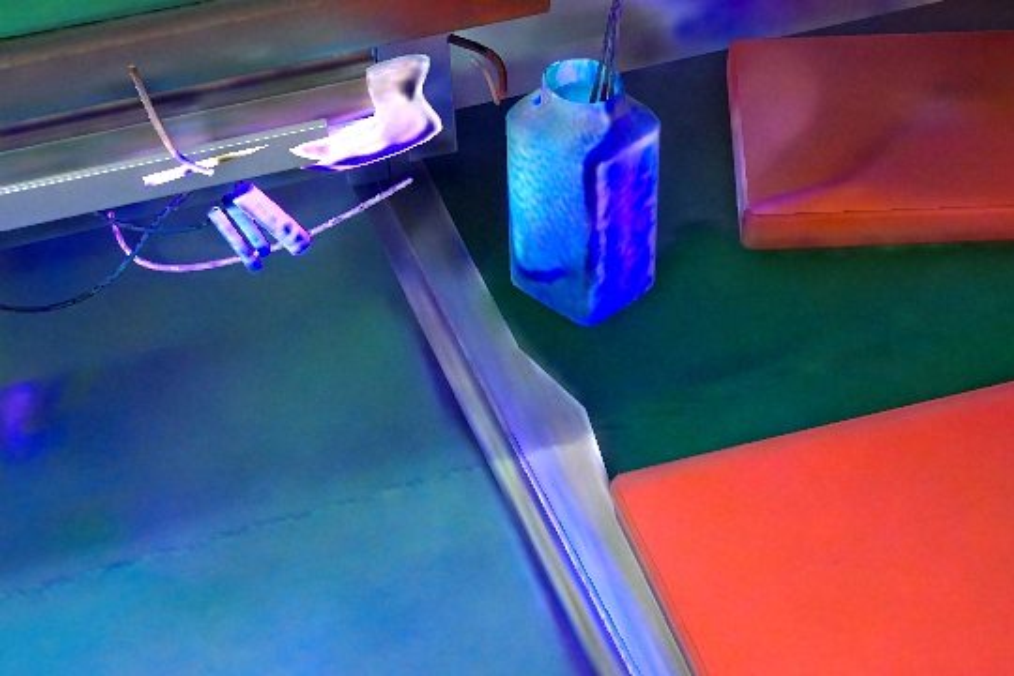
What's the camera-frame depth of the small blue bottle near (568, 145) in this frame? 33.8 inches
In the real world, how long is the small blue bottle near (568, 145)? 5.3 inches
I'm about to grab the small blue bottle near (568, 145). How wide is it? 2.9 inches
